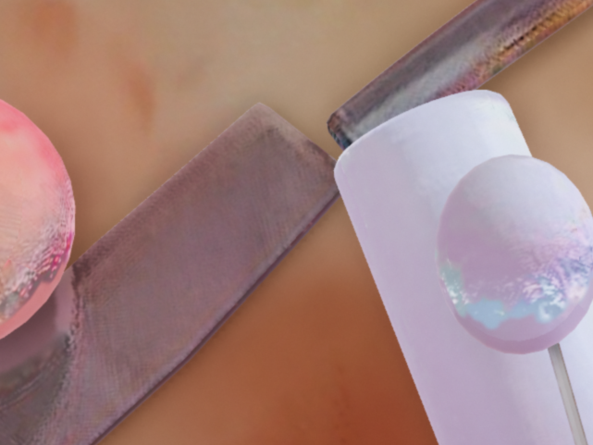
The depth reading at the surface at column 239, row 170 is 577 millimetres.
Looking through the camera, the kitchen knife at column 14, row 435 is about 577 millimetres away.
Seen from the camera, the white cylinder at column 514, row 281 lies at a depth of 442 millimetres.
